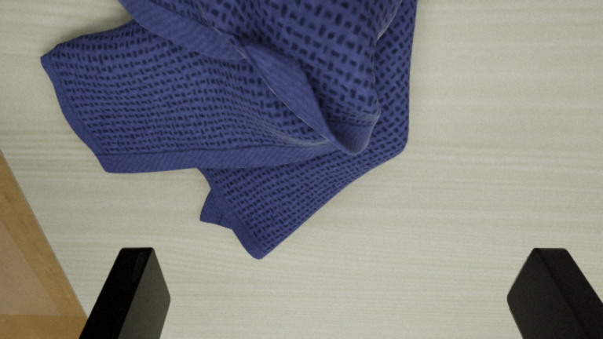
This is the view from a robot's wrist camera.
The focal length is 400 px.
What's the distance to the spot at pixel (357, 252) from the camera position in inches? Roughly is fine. About 12 inches
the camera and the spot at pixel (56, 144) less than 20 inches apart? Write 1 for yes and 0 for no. 1
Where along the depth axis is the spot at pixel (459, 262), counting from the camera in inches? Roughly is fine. About 12 inches
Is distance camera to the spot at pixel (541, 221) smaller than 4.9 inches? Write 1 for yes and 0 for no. 0
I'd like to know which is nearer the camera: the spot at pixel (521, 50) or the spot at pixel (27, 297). The spot at pixel (521, 50)
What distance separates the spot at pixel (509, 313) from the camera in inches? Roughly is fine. About 14 inches
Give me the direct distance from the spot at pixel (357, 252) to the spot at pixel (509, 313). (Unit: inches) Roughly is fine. About 6 inches
